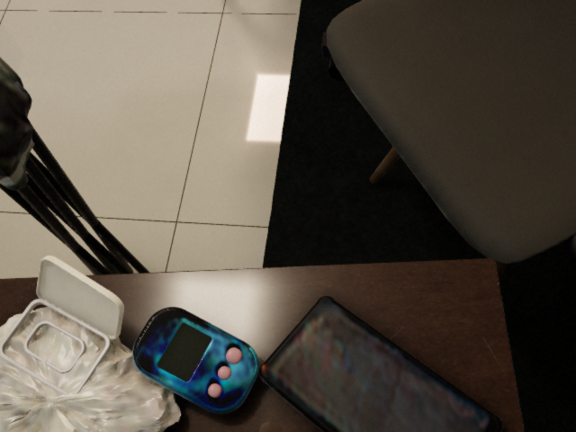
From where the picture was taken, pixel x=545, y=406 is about 1.098 metres away.
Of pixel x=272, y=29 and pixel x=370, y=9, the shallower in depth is pixel x=370, y=9.
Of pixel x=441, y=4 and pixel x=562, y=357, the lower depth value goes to pixel x=441, y=4.
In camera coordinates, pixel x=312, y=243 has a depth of 1.295 metres.
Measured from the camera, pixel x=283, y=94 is 1.485 metres away.
